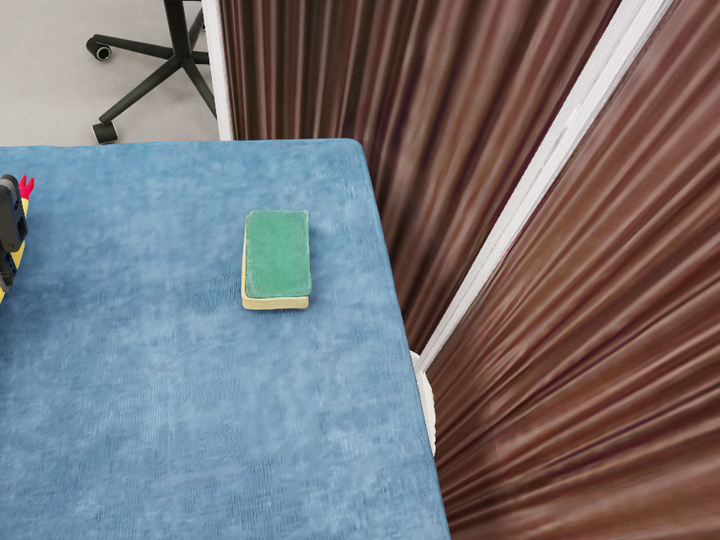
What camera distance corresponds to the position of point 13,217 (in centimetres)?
43.1

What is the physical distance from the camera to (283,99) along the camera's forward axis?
776 millimetres

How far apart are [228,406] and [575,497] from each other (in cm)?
36.0

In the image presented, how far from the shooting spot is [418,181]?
0.79 m

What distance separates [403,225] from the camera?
0.88m

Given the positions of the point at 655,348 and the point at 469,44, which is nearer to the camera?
the point at 655,348

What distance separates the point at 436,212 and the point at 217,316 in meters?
0.40

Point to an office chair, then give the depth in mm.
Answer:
(180, 60), 1602 mm

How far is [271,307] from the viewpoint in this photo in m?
0.58

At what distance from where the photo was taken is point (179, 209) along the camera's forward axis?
631mm

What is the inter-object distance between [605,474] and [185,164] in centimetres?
57.0

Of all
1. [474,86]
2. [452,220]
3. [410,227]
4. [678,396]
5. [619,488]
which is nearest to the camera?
[678,396]

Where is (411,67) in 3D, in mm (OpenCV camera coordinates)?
(61, -241, 640)

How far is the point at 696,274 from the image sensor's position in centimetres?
39.5

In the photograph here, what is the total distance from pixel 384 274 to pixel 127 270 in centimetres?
28.0

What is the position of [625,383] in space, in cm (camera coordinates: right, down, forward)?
(22.9, 9.8, 46.4)

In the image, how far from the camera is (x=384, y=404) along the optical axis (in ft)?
1.78

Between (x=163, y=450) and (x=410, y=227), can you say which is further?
(x=410, y=227)
